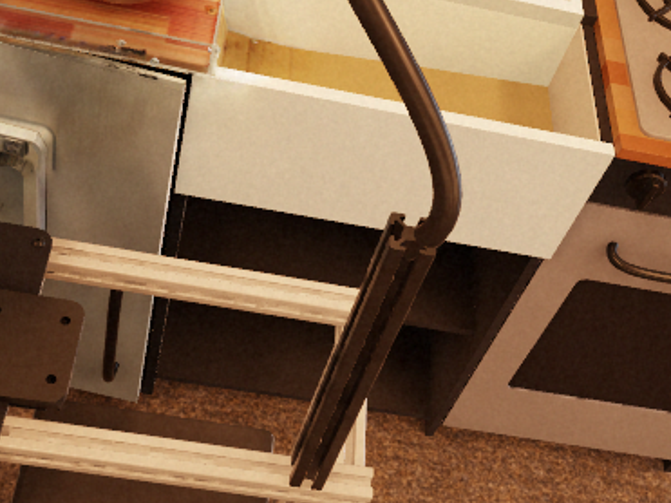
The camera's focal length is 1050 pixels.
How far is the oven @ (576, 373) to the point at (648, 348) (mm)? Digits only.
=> 84
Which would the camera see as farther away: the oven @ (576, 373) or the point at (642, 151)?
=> oven @ (576, 373)
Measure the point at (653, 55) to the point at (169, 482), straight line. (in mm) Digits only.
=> 568
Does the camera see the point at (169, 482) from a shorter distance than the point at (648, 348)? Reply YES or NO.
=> YES
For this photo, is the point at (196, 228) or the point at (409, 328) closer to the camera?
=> point at (196, 228)
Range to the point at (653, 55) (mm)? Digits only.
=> 908
